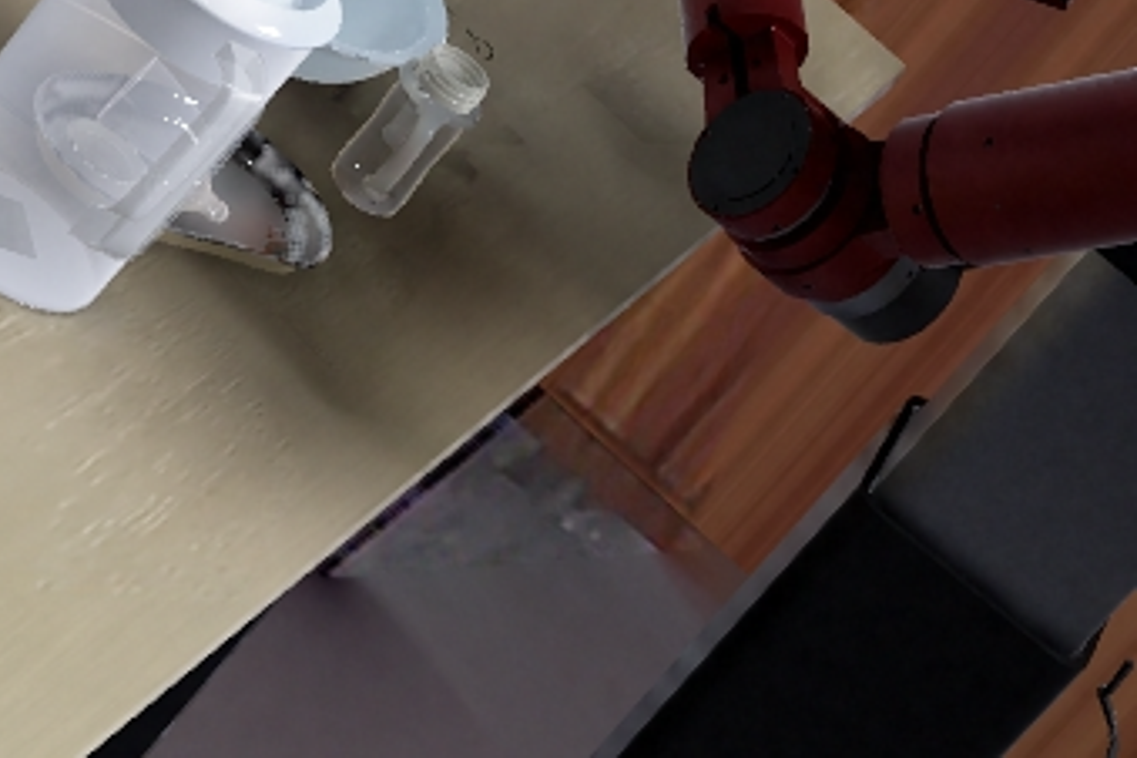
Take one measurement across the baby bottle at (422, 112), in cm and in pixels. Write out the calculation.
True size ≈ 10.6 cm
Opposite edges: (348, 197), (471, 57)
Size in the image = √((471 - 348)² + (197 - 57)²) = 186 px
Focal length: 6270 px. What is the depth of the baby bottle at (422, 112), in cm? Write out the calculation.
Distance = focal length × true size / size in the image = 6270 × 10.6 / 186 = 357.3 cm
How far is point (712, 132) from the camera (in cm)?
322.4
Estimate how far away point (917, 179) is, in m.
3.159
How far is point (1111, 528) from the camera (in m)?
3.526
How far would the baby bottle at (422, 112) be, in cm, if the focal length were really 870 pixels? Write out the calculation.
Distance = focal length × true size / size in the image = 870 × 10.6 / 186 = 49.6 cm
